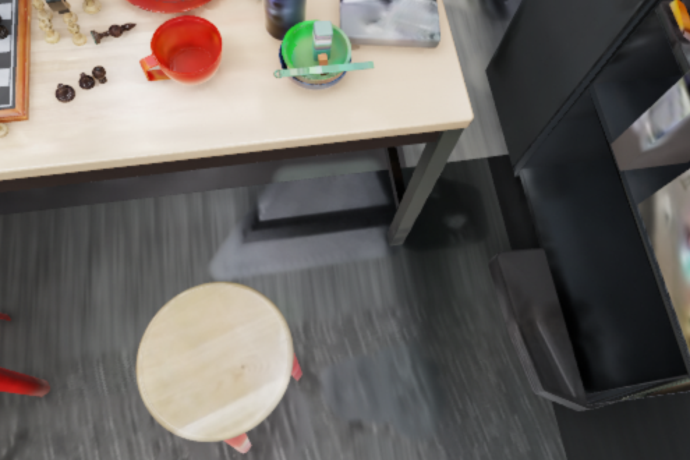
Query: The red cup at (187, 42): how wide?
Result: Probably around 0.14m.
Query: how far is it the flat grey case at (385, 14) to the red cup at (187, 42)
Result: Close to 0.43m.
